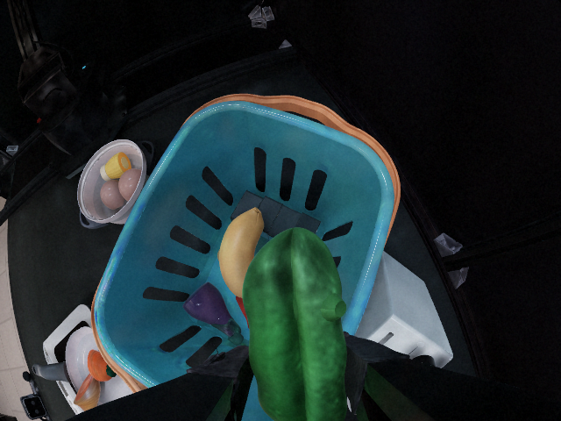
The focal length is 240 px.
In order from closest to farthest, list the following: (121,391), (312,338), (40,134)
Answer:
1. (312,338)
2. (121,391)
3. (40,134)

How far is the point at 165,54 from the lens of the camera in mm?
403

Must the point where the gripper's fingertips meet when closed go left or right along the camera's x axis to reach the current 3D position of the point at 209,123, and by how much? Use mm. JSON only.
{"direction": "left", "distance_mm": 68}

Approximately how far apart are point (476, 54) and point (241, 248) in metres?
0.273

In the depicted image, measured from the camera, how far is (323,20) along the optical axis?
0.289 m

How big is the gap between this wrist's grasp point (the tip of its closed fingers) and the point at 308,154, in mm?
162

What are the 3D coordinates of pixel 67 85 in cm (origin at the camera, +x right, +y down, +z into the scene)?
(-33.1, -19.5, 23.3)

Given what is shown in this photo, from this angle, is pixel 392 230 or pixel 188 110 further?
pixel 188 110

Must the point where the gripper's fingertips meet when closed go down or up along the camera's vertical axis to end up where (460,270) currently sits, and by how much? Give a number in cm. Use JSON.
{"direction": "down", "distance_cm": 2.1}

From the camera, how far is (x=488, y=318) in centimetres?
21.0

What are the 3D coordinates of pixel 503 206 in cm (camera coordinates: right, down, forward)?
(21.5, -0.4, 16.1)

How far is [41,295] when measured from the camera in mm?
253

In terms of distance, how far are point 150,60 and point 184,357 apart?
0.547m

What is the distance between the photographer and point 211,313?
22.4 centimetres

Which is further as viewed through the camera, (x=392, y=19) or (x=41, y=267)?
(x=41, y=267)

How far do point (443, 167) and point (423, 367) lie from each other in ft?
0.835

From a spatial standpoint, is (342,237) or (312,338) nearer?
(312,338)

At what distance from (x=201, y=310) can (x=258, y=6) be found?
582mm

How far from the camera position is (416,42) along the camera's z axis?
6.86 inches

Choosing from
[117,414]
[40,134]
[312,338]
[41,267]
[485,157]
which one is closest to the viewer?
[117,414]

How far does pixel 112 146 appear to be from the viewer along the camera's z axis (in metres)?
0.272

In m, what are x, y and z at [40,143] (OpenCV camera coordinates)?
(-0.580, -0.162, 0.357)

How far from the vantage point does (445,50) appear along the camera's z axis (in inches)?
5.88

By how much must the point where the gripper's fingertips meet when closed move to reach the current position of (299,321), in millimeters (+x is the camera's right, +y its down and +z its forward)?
(0, -18, -14)

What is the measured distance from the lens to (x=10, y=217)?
29.9cm

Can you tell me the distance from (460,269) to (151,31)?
0.674 m

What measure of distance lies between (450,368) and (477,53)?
371mm
